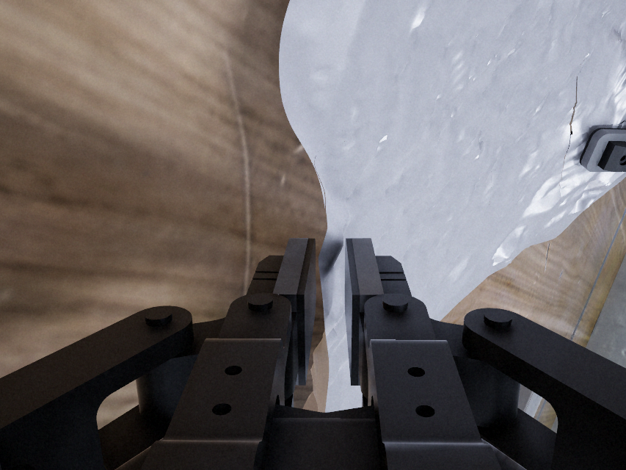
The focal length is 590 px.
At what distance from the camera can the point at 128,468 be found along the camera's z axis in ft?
0.250

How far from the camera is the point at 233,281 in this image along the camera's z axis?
190 millimetres

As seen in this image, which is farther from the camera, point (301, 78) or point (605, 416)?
point (301, 78)

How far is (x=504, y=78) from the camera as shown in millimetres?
239

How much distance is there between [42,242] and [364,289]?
72 millimetres

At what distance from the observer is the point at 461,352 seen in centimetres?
10.8

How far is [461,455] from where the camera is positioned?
0.212 feet

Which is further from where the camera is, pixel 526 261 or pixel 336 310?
pixel 526 261

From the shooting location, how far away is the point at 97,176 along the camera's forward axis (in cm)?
13.8

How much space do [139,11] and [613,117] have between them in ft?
0.857

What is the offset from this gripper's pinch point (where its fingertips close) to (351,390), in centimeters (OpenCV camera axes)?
(1.2, 5.2, 9.3)

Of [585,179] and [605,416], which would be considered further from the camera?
[585,179]

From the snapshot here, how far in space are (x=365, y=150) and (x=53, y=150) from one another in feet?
0.265

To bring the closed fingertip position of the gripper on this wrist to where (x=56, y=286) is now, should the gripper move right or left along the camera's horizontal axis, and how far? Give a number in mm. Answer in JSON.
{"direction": "left", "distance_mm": 64}

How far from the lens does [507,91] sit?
245 mm

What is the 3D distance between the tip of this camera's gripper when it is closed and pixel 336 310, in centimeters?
1.6

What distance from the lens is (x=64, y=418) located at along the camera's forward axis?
9.0 centimetres

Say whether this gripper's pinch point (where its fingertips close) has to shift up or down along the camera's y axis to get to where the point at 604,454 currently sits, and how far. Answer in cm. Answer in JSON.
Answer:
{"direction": "down", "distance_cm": 2.0}

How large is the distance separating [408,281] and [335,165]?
0.360ft

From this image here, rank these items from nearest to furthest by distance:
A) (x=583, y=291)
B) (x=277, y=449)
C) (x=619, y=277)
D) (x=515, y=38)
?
(x=277, y=449)
(x=515, y=38)
(x=583, y=291)
(x=619, y=277)

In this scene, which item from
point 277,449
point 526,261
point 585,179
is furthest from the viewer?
point 526,261

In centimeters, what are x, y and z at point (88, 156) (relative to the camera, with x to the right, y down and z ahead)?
(-5.0, -1.8, 13.4)

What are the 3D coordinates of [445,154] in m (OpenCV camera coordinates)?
(0.053, -0.032, 0.234)

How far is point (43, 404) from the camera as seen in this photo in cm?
8.7

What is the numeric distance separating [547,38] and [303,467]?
0.224 m

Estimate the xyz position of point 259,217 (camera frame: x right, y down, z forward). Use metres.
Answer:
(-0.017, -0.006, 0.189)
